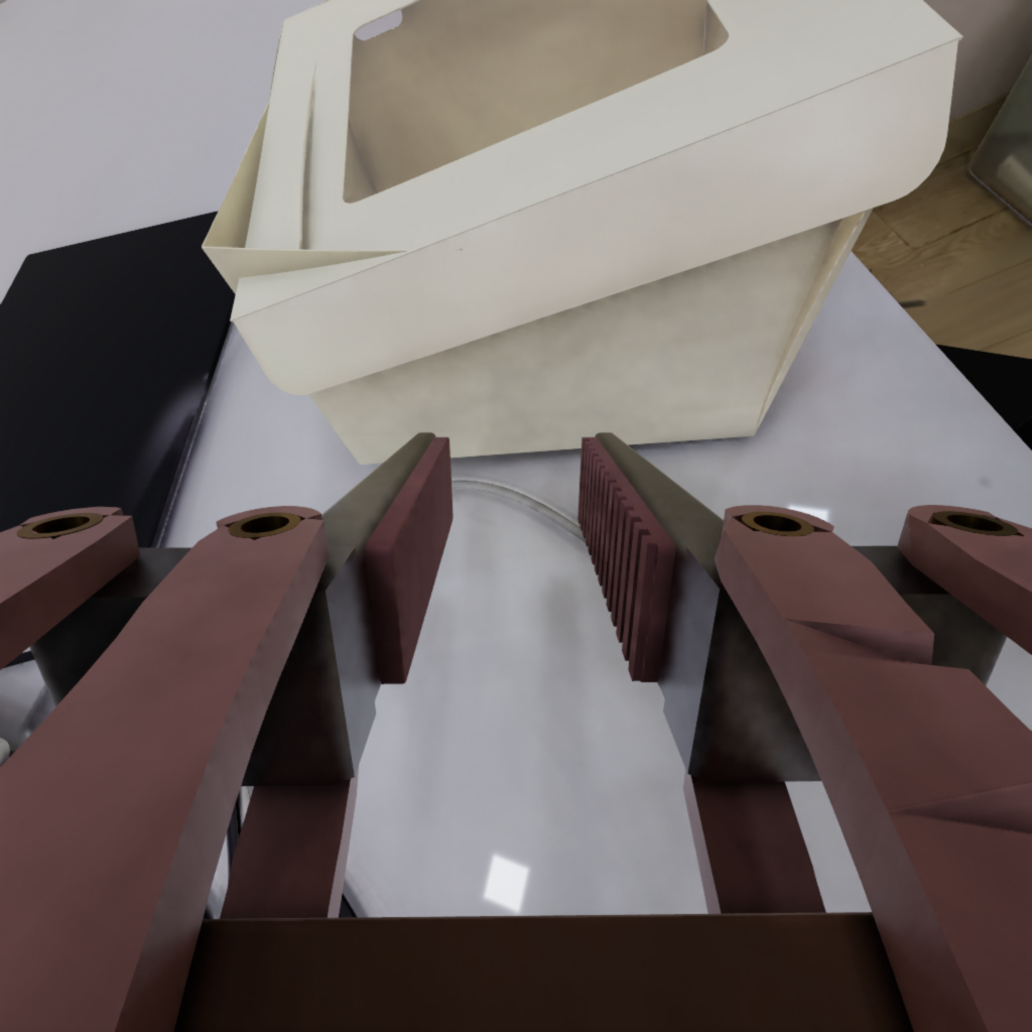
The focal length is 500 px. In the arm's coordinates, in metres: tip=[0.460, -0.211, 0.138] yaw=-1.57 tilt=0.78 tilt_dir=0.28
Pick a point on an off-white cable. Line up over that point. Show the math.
Off-white cable: at (575, 531)
Where the gripper would land: (557, 549)
Gap right in the image: about 0.007 m
Gap up in the image: about 0.004 m
Image right, in the arm's axes = (cos(yaw), sin(yaw)) = (cos(-1.57), sin(-1.57)) = (0.001, -1.000)
Image up, in the arm's axes = (-sin(yaw), cos(yaw)) = (1.000, 0.001)
Move = gap right * image right + gap up * image up = 0.007 * (0.001, -1.000) + 0.004 * (1.000, 0.001) = (0.004, -0.007) m
New position = tip + move = (0.460, -0.211) + (0.004, -0.007) = (0.464, -0.218) m
Length of the move = sqrt(0.004^2 + (-0.007)^2) = 0.008 m
Lined up already (within 0.02 m)? 0.008 < 0.02, so yes
